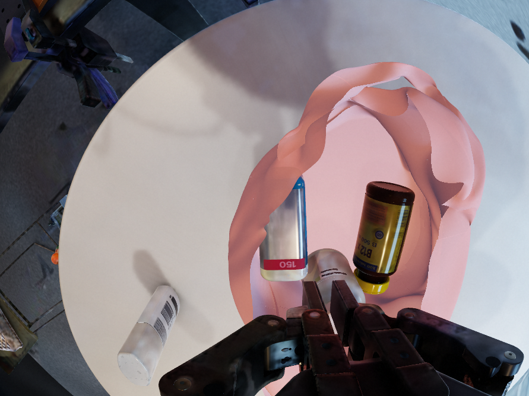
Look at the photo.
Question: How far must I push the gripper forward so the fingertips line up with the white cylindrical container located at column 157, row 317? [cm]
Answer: Around 9.9 centimetres.

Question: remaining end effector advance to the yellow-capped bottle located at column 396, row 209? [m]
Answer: Around 0.087 metres.

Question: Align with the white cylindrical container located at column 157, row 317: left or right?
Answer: Left.

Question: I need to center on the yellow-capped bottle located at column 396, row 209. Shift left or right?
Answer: Right.

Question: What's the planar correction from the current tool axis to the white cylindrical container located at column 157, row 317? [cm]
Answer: 14.3 centimetres to the left, 7.6 centimetres down.

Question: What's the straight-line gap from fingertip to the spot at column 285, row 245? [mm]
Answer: Around 83 millimetres.

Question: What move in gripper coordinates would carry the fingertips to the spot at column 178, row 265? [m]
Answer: 0.132 metres to the left, 0.037 metres down, 0.151 metres forward.

